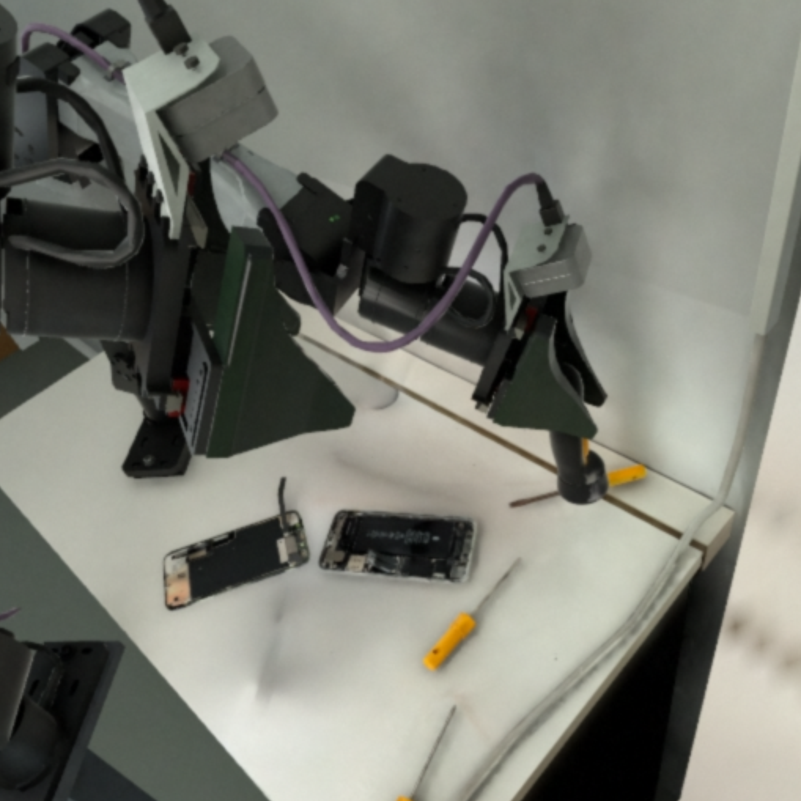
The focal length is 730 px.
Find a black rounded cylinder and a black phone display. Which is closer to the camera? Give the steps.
Black rounded cylinder: pixel (581, 472), depth: about 62.5 cm
Black phone display: pixel (265, 540), depth: about 75.3 cm
Depths: 62.5 < 75.3
Answer: black rounded cylinder
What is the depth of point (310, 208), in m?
0.552
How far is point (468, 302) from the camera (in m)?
0.536
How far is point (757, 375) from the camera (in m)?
0.541
